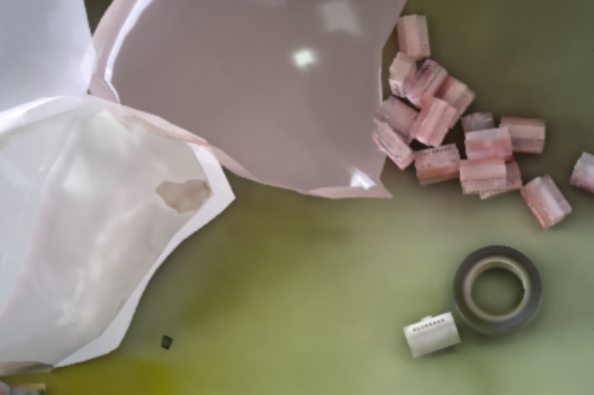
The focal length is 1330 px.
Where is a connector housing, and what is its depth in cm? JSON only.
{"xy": [497, 146], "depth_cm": 91.5}
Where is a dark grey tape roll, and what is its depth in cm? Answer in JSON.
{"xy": [463, 301], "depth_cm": 89.0}
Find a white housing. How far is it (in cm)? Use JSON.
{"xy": [440, 337], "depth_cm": 88.6}
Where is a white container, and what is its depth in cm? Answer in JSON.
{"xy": [2, 86], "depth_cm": 94.0}
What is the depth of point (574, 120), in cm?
93.8
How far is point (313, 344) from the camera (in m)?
0.916
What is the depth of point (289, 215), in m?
0.953
